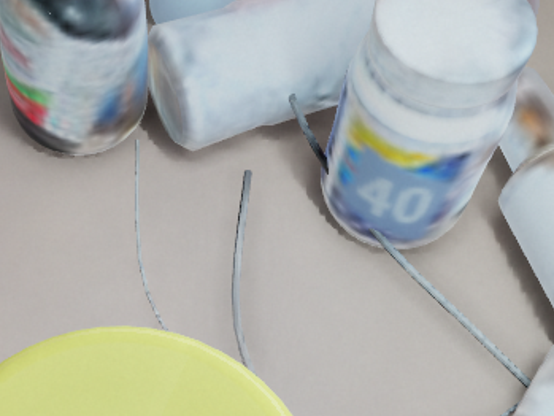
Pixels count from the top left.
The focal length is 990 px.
(1) Please give distance of the white bottle at (415, 172) from point (350, 46).
Solution: 74 millimetres.
(2) I need to know: is the white bottle at (415, 172) over 690 millimetres from the camera? Return a boolean.
Solution: False
(3) Give me the depth of point (350, 46).
Solution: 415 millimetres.
(4) Estimate the distance that separates point (140, 407) and point (329, 73).
Solution: 328 millimetres.
(5) Identify whichever of point (329, 73) and point (473, 146) lies farther from the camera.
Solution: Point (329, 73).
(6) As seen in the photo, which lies farther from the camera: point (140, 407) or point (551, 405)?
Solution: Point (551, 405).
(7) depth from camera for point (392, 162)
Solution: 366 millimetres.
(8) How far apart are point (392, 162) and point (503, 115) in real space, point to point?
Solution: 41 millimetres.
